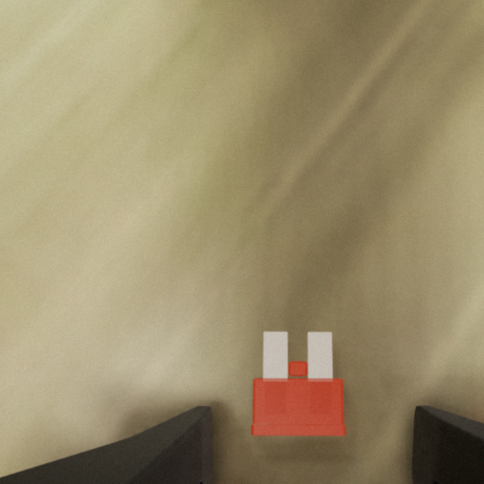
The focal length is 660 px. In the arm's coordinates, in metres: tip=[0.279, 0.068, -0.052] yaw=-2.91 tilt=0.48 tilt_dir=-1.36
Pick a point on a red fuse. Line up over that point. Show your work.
Red fuse: at (284, 406)
Spot straight below the gripper: (309, 437)
Gap right in the image: about -0.005 m
Gap up in the image: about 0.005 m
Image right, in the arm's axes = (cos(yaw), sin(yaw)) = (cos(-2.91), sin(-2.91)) = (-0.973, -0.230)
Image up, in the arm's axes = (-sin(yaw), cos(yaw)) = (0.230, -0.973)
Move = gap right * image right + gap up * image up = -0.005 * (-0.973, -0.230) + 0.005 * (0.230, -0.973) = (0.006, -0.004) m
Goal = tip + move = (0.279, 0.068) + (0.006, -0.004) = (0.285, 0.064) m
Length of the move = sqrt(0.006^2 + (-0.004)^2) = 0.007 m
Lined up before moving (within 0.02 m)? 0.007 < 0.02, so yes
